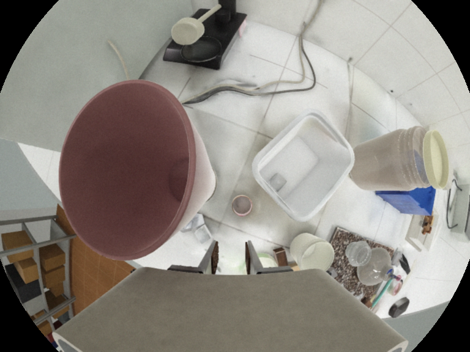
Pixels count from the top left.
the margarine tub at <312, 156> along-axis offset from fingertips	71 mm
lens-to-spot at pixel <273, 170> distance	268 mm
nearest to gripper (the off-white plastic container at <309, 255> | the beige cable at <199, 94>)	the off-white plastic container
